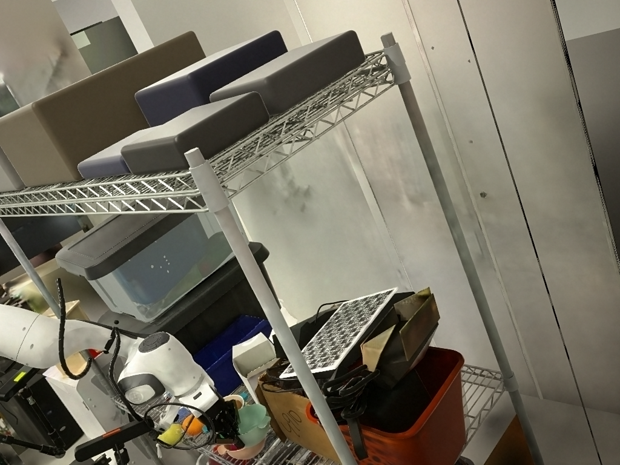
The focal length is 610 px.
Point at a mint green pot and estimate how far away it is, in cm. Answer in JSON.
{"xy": [255, 416], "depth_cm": 155.5}
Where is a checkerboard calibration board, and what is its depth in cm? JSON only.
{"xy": [348, 314], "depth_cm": 148.4}
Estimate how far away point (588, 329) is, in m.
2.061
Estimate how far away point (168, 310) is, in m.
1.987
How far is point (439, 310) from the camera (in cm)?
250.0
